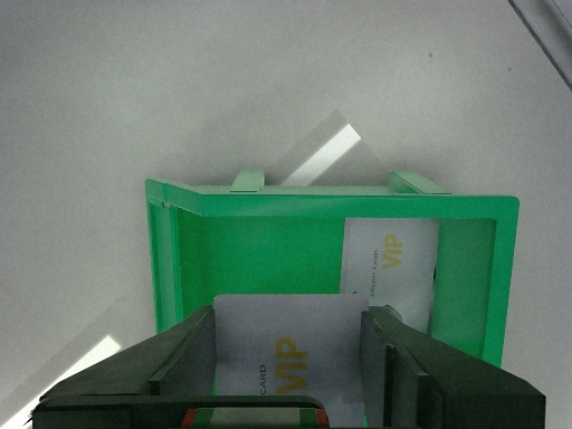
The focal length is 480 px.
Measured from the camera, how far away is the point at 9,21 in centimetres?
26.9

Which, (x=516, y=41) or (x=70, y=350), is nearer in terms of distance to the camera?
(x=516, y=41)

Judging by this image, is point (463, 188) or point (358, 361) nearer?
point (358, 361)

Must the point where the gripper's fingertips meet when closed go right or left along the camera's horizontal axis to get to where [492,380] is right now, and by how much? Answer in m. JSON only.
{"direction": "right", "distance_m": 0.045}

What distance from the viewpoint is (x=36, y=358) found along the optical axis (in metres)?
0.316

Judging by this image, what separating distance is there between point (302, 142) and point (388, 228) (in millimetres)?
73

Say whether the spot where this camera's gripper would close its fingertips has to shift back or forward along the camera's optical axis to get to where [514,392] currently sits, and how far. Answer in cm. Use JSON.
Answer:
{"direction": "back", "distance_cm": 7.8}

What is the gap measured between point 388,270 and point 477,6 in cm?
16.1

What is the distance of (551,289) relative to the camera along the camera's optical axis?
309 mm

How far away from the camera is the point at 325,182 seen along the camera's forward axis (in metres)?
0.292

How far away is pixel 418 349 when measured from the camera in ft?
0.425

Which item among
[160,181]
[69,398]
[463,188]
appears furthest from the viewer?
[463,188]

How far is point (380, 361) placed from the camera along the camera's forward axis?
139 millimetres

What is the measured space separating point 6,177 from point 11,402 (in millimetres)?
154

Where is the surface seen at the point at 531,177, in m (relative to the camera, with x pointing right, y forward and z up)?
(0.149, 0.293, 0.023)

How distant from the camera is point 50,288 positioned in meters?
0.305

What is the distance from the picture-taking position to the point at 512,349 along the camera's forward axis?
0.319 metres

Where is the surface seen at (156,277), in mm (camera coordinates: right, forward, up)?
(-72, 269, -35)

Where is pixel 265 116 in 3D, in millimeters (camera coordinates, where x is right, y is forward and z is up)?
(-12, 282, 57)

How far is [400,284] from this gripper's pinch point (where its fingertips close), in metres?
0.138

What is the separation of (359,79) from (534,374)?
22.8 cm

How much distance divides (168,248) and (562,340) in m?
0.261

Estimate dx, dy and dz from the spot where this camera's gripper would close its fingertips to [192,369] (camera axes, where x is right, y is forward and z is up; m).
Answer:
(-0.028, -0.044, 0.004)

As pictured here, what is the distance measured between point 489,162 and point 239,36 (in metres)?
0.166

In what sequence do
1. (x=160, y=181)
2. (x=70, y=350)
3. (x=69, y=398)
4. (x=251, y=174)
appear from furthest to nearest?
1. (x=70, y=350)
2. (x=251, y=174)
3. (x=160, y=181)
4. (x=69, y=398)

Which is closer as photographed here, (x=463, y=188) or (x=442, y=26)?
(x=442, y=26)

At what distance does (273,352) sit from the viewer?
171 mm
